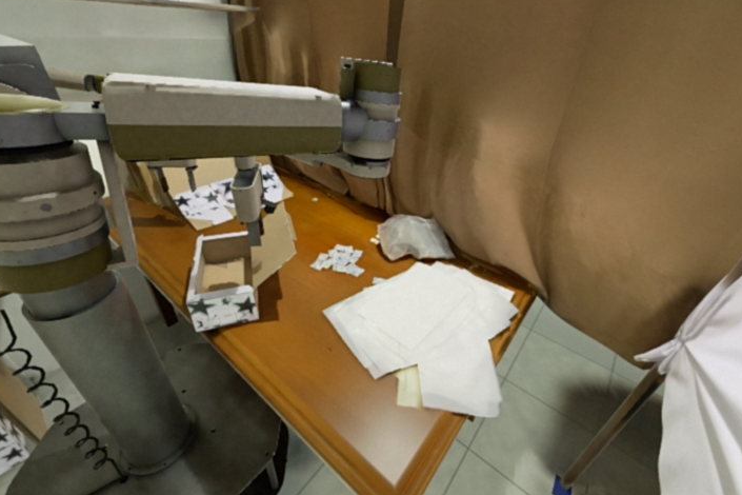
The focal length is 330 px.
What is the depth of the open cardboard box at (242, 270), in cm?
76.4
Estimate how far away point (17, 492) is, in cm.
84.1
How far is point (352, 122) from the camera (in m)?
0.396
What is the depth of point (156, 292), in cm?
162.8
